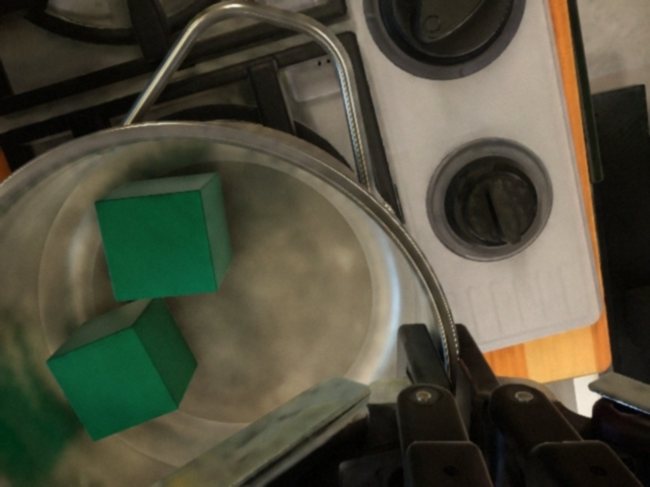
**Question:** Estimate the camera's range to point (626, 141). I need it in centimetres. Tell me briefly.
**Answer:** I'd estimate 78.7cm.

**Question:** What's the z-distance of the green cube at (183, 250) from the camera in centimetres? Tell me briefly.
**Answer:** Approximately 17.1cm.

**Question:** Pick the nearer of point (646, 27) and the stove knob at (491, 219). Tell me briefly.
**Answer:** The stove knob at (491, 219) is closest.

**Question:** camera to point (548, 206) distance pls
I need it in centimetres. Tell me briefly.
**Answer:** Somewhere near 25.0cm.

**Question:** How far from the camera would you say point (439, 212) is in centimetres? Tell me briefly.
**Answer:** 25.0cm.

